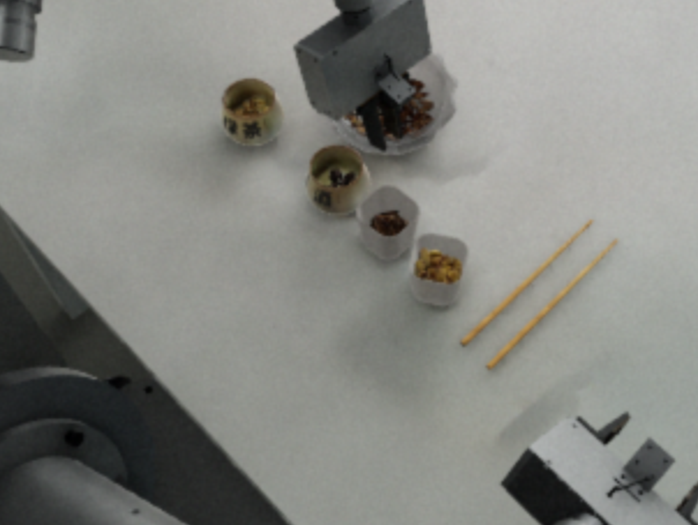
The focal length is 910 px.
Prompt: Say how far point (585, 49) is from the white square cup near (419, 287). [centimeters] Format: JSON
Response: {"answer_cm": 47.6}

Prompt: How far away does the cream ceramic cup near (324, 160) sit from the point where this was shot, in centimeters? Format: JSON
Response: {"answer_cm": 114.2}

Prompt: Tell me the distance from the viewpoint to the white square cup near (419, 287). [centimeters] Format: JSON
Response: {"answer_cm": 103.5}

Prompt: Estimate the distance from the camera to point (578, 278). [centimeters] Format: JSON
Response: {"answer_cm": 107.2}

Prompt: Looking from the camera, how much further away is point (49, 54) than point (585, 257), in centimeters? Format: JSON
Response: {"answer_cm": 18.2}

Prompt: Compute the depth of point (585, 49) in camera coordinates. [centimeters] Format: JSON
Response: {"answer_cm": 125.8}

Prompt: Which is further off, point (285, 24) or point (109, 283)? Format: JSON
Response: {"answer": "point (285, 24)"}

